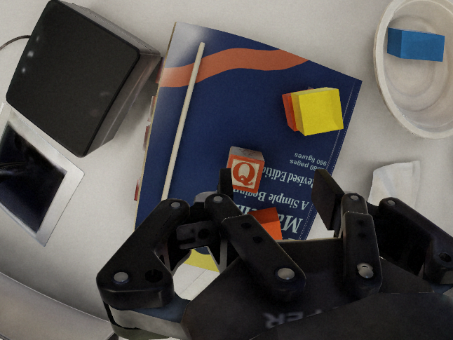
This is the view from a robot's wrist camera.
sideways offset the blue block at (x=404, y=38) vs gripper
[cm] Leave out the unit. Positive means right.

+15.2

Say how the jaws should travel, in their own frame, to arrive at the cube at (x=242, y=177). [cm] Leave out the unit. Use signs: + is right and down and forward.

[-1.4, +2.5, +6.0]

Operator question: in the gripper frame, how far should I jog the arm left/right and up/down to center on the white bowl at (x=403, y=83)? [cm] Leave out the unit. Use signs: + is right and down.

[+17.5, -6.0]

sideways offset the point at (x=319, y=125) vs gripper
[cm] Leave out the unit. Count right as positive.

+3.9

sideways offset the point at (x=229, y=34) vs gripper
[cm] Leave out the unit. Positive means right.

-2.4

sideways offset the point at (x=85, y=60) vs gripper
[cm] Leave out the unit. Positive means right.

-15.1

